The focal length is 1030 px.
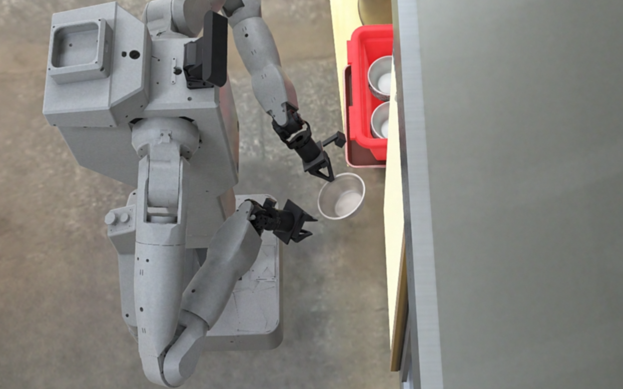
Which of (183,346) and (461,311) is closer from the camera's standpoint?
(461,311)

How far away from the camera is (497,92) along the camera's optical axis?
80.98 inches

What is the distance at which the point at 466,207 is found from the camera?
195.7 centimetres

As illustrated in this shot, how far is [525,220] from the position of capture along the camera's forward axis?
6.369 feet

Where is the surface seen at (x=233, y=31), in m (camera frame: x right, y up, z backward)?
(-0.217, 0.451, -2.852)

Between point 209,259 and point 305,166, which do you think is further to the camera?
point 305,166

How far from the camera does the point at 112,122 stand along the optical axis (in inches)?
88.83

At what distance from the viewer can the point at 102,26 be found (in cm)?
222.7

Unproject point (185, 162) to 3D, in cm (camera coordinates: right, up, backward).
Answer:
(-28.5, 7.3, -233.1)

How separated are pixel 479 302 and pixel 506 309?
0.050m

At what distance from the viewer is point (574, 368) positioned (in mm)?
1823

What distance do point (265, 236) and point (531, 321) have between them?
5.659 ft

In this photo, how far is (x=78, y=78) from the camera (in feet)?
7.307

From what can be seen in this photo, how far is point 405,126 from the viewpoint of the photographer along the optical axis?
2033 mm

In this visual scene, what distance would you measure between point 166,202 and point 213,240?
0.267 meters

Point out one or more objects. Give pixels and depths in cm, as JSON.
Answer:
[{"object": "small metal bowl", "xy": [336, 201], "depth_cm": 289.9}]

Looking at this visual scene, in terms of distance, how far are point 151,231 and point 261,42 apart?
734 mm

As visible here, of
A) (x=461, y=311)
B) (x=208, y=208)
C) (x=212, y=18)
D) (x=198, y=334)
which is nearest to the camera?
(x=461, y=311)
